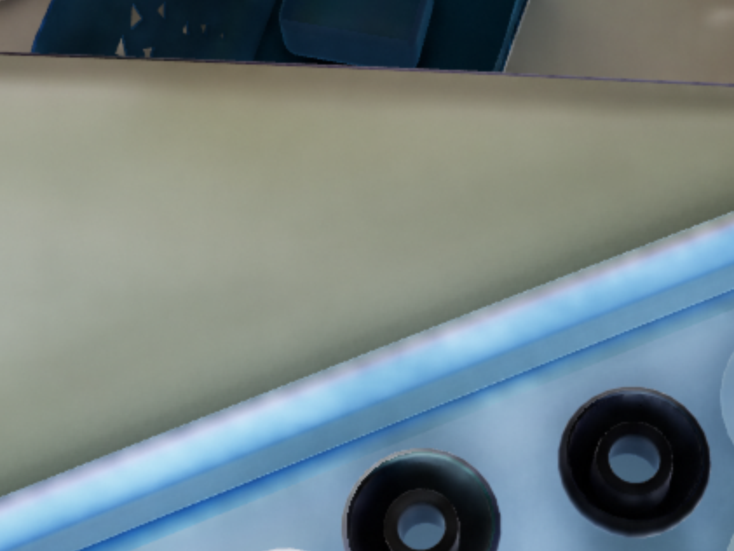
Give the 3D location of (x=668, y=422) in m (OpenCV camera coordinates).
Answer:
(0.028, 0.014, 0.134)

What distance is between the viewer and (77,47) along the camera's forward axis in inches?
33.80

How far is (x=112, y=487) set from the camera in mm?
141

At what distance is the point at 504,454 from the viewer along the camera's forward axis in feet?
0.457

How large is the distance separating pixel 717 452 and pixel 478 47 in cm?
95.6

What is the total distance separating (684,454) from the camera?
134 mm

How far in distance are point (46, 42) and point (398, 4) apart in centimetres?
29.4

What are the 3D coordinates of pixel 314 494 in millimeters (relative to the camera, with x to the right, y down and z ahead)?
(-5, 21, 139)

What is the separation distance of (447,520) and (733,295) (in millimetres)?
38

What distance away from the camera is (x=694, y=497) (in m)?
0.127

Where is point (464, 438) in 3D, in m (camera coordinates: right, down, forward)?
(0.009, 0.016, 0.140)

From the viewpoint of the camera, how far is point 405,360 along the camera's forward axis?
142mm

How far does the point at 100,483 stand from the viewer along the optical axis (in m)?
0.140

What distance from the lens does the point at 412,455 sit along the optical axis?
0.131m

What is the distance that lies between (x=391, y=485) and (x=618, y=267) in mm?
31

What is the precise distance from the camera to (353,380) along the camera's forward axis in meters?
0.142

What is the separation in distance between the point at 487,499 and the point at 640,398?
0.017 m
